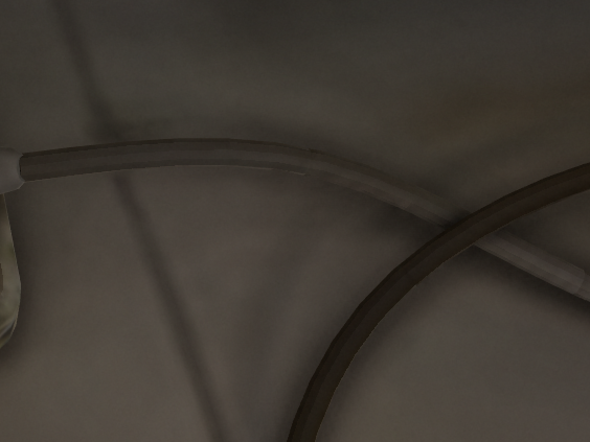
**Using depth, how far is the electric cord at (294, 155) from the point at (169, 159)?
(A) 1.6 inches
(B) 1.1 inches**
B

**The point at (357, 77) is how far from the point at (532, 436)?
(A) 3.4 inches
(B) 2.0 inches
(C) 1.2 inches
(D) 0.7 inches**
A

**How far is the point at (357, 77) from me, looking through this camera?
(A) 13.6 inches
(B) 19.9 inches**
B

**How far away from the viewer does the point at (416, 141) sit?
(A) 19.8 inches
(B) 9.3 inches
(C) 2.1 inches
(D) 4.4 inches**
A

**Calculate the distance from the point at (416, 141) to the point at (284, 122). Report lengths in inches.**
1.1 inches

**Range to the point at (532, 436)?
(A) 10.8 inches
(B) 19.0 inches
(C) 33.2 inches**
B

